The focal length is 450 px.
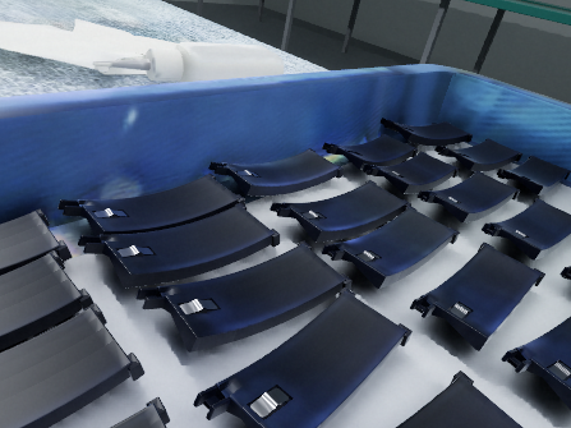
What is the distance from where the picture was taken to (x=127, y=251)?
0.385 ft

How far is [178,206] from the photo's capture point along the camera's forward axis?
0.148 metres

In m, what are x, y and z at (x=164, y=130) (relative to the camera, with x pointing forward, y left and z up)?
(0.154, 0.043, 0.029)

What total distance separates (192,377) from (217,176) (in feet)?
0.315

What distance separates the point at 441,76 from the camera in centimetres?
28.5

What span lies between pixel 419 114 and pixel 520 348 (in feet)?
0.642

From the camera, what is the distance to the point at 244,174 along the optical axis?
170mm

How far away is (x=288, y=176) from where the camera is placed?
183mm

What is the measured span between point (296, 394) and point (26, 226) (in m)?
0.087

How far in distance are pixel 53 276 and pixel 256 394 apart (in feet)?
0.191

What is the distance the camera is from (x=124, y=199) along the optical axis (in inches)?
5.65

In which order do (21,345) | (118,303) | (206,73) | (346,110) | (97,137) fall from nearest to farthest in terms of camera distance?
(21,345) → (118,303) → (97,137) → (346,110) → (206,73)

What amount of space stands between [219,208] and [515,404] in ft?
0.330

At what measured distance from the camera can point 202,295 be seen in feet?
0.366

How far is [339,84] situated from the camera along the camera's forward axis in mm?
216

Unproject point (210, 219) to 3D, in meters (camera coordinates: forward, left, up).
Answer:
(0.145, 0.025, -0.002)

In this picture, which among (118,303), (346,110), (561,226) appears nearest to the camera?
(118,303)

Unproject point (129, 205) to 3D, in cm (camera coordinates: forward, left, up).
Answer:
(14.2, 5.1, 0.3)

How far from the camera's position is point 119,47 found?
1.050ft

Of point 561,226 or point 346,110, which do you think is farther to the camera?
point 346,110

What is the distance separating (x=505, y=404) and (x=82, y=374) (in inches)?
3.90

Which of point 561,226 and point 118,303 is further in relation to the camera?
point 561,226
